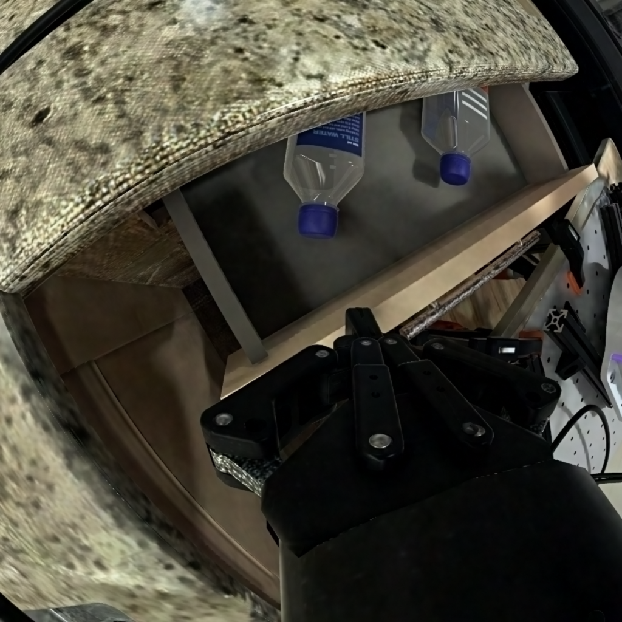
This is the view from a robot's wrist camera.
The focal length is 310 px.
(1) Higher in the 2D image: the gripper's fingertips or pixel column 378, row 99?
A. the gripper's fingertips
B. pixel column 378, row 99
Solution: B. pixel column 378, row 99
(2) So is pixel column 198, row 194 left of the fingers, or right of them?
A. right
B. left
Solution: B. left
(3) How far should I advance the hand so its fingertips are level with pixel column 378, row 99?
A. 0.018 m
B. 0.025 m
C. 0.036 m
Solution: C. 0.036 m
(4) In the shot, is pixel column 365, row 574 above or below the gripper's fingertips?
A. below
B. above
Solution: A. below
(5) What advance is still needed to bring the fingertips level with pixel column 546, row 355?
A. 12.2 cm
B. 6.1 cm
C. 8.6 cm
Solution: B. 6.1 cm
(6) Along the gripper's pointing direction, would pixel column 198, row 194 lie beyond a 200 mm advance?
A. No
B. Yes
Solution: A. No
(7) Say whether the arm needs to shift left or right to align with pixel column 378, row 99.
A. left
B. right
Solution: B. right
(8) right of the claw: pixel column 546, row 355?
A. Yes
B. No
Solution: A. Yes
